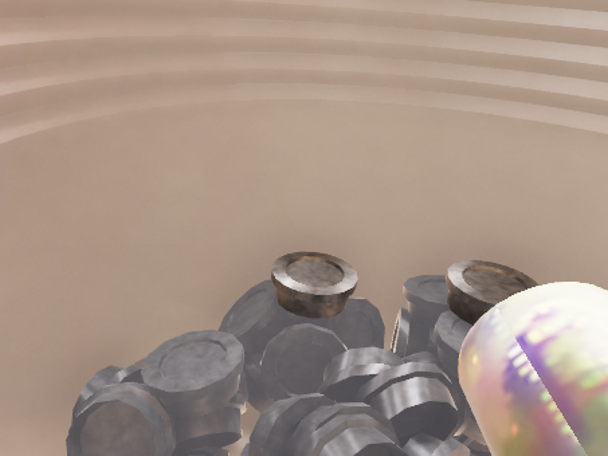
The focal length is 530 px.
Tell me the distance from the viewpoint to the surface at (244, 384). Reply in plain English. Somewhere near 13.5 centimeters.
Tell me the distance from the viewpoint to the metal cap near (332, 278). Reply in plain English. Somewhere near 14.7 centimeters.
Tell me the distance from the viewpoint to the surface at (553, 350). Reply in plain English. Somewhere near 7.2 centimeters.
Tell me the distance from the viewpoint to the surface at (321, 212). Reply in plain English. Somewhere near 16.6 centimeters.
